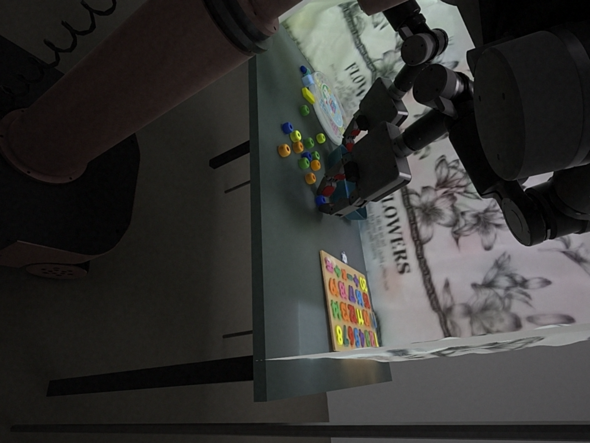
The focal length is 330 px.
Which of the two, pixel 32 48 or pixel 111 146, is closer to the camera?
pixel 111 146

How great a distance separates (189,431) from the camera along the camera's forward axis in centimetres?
51.6

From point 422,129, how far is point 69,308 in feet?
3.480

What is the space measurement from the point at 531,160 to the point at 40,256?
0.972 meters

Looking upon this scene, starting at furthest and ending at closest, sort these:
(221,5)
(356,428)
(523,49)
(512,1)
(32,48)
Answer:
(32,48)
(221,5)
(356,428)
(512,1)
(523,49)

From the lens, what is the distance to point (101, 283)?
42.40 inches

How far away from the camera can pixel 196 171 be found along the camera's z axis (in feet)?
5.318

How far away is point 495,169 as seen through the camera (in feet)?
0.844

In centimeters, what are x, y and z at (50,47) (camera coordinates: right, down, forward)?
(-41.5, -29.5, 56.2)

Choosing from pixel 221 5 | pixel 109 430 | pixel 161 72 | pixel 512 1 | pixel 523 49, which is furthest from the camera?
pixel 109 430

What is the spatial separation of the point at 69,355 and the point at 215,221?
0.829 meters

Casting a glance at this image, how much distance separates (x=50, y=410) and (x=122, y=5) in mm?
1624

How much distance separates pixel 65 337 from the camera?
94.6cm

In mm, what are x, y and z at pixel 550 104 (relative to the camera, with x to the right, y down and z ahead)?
(146, -67, 189)

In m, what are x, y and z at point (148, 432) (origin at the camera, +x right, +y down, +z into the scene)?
(-0.248, 0.356, 0.561)

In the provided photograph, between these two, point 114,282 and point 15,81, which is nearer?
point 15,81

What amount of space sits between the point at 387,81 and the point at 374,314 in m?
0.654

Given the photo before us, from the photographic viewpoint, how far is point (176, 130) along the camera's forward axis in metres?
1.584

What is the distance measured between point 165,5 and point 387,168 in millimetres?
477

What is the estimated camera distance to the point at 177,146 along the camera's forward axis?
5.118 feet

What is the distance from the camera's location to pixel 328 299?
74.8 centimetres

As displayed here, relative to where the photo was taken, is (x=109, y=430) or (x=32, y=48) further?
(x=32, y=48)

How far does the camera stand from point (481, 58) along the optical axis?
23.4 centimetres
